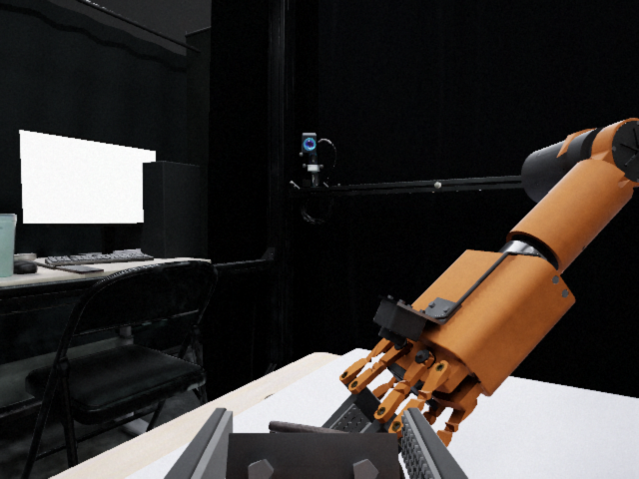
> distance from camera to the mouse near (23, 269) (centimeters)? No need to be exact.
123 cm
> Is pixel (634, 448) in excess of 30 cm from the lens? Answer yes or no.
yes
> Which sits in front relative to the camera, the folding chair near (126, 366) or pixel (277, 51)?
the folding chair near (126, 366)
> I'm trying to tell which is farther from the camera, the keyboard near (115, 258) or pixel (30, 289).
the keyboard near (115, 258)
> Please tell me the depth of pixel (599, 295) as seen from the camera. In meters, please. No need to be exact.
1.27 m
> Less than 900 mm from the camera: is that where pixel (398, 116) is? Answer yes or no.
no
